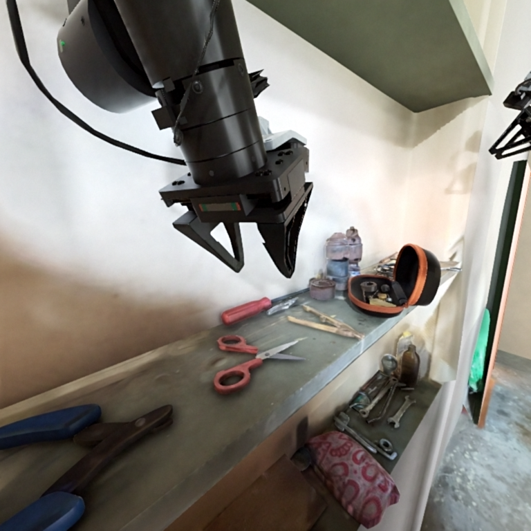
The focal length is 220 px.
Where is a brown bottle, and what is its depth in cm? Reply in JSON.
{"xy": [411, 361], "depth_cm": 78.2}
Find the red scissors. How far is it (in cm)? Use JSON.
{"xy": [272, 353], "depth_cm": 29.0}
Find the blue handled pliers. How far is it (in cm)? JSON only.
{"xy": [51, 508], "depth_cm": 13.6}
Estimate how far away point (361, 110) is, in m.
0.539
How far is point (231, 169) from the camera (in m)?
0.142
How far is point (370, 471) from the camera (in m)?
0.517
